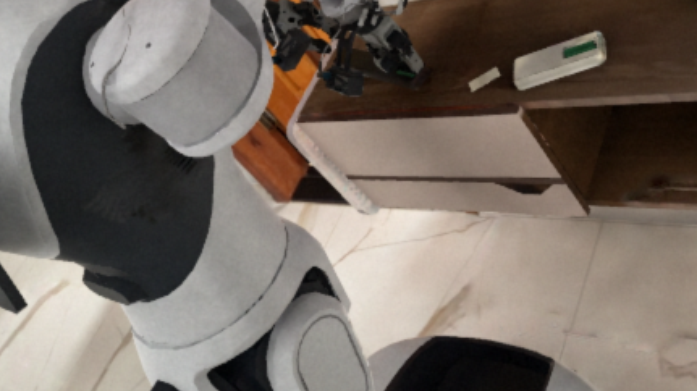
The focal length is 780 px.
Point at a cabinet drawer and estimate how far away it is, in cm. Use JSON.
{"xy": [429, 151], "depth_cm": 131.2}
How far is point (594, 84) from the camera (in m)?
1.073
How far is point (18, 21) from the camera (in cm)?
66.0
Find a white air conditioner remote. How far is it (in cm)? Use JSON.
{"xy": [528, 71], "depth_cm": 113.4}
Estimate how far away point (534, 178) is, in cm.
124.9
